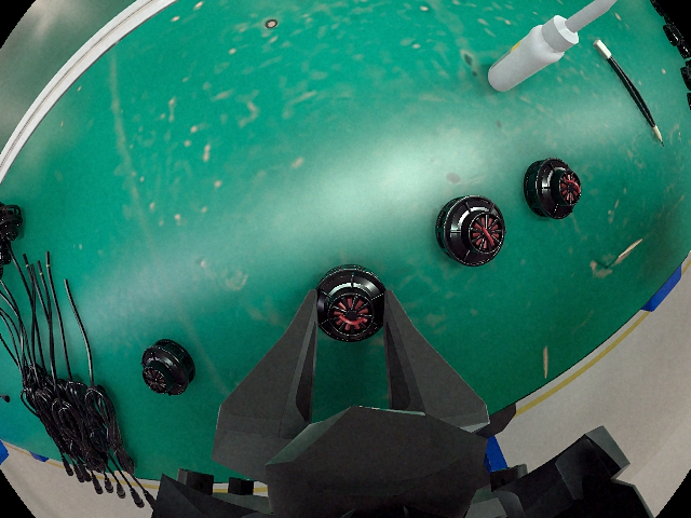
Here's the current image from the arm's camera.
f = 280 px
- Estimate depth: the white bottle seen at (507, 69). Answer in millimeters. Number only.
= 113
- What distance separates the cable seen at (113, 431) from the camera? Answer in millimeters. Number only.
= 162
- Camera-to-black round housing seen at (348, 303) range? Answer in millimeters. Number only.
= 124
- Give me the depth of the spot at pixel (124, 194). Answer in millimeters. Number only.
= 143
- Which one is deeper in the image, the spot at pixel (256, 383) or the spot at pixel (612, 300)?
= spot at pixel (612, 300)
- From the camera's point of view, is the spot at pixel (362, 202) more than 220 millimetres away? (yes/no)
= no
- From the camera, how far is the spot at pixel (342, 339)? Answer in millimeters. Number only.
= 139
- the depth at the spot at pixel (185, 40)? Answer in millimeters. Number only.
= 126
